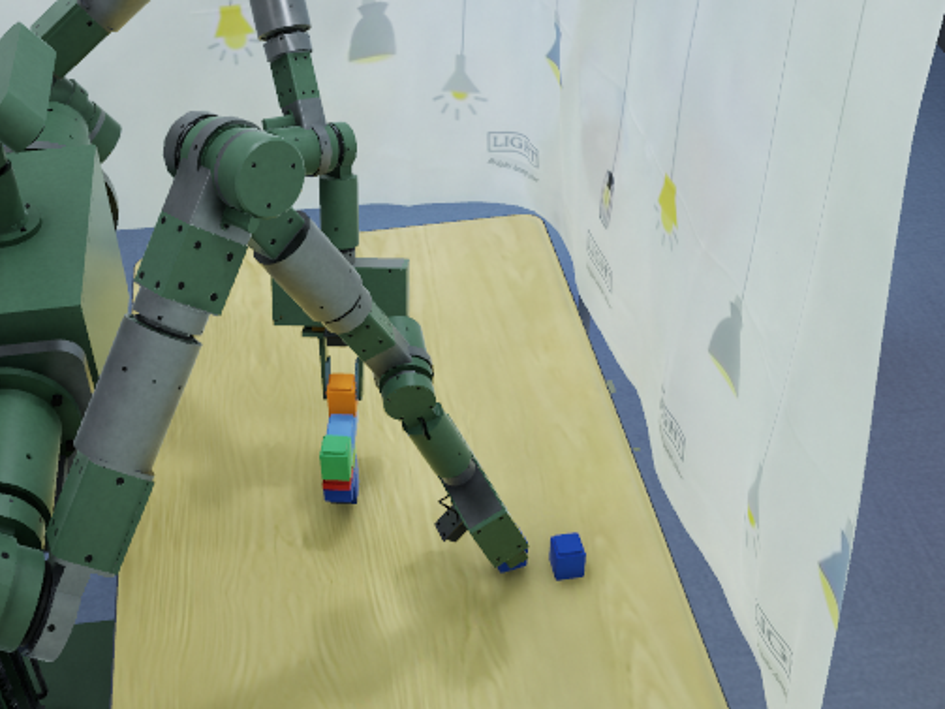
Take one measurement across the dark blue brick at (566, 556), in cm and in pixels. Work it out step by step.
True span ≈ 5.2 cm
Opposite edges: (564, 534), (570, 579)
Span in pixels = √((570 - 564)² + (579 - 534)²) = 45 px
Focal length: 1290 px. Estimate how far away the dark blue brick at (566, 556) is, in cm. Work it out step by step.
Distance = focal length × true span / span in pixels = 1290 × 5.2 / 45 = 149.1 cm
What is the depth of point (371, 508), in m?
1.538
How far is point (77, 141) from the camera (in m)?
1.489
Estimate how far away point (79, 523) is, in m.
1.016
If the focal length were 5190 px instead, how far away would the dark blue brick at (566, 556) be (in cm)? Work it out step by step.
Distance = focal length × true span / span in pixels = 5190 × 5.2 / 45 = 599.7 cm
